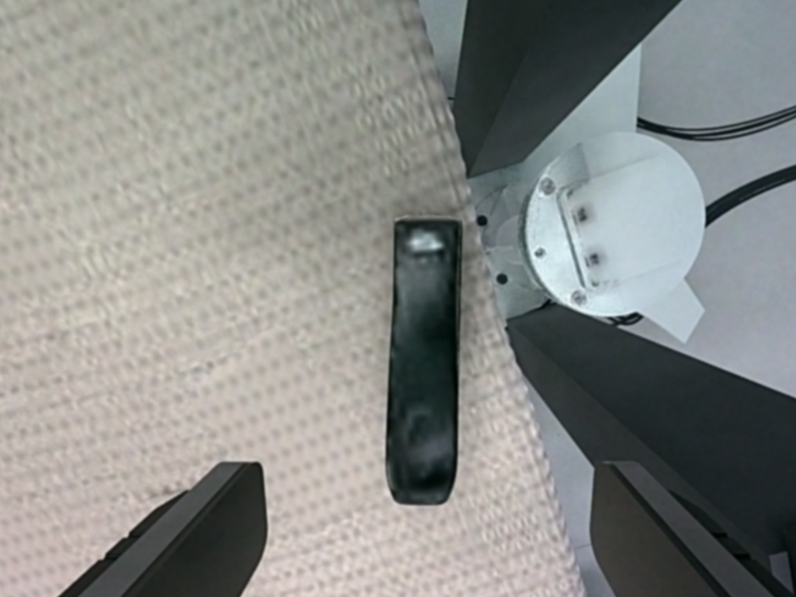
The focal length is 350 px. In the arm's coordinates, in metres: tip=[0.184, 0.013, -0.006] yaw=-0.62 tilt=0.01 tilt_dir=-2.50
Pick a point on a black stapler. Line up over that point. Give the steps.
Black stapler: pixel (436, 457)
Going straight down, the gripper lands at: (430, 392)
Error right in the image: about 0.002 m
Error up in the image: about -0.024 m
Image right, in the arm's axes = (cos(yaw), sin(yaw)) = (cos(-0.62), sin(-0.62)) = (0.814, -0.581)
Image up, in the arm's axes = (-sin(yaw), cos(yaw)) = (0.581, 0.814)
Move = error right * image right + error up * image up = 0.002 * (0.814, -0.581) + (-0.024) * (0.581, 0.814) = (-0.012, -0.021) m
New position = tip + move = (0.184, 0.013) + (-0.012, -0.021) = (0.172, -0.008) m
Length of the move = sqrt((-0.012)^2 + (-0.021)^2) = 0.024 m
Lined up before the move (within 0.02 m)? 0.024 >= 0.02, so no
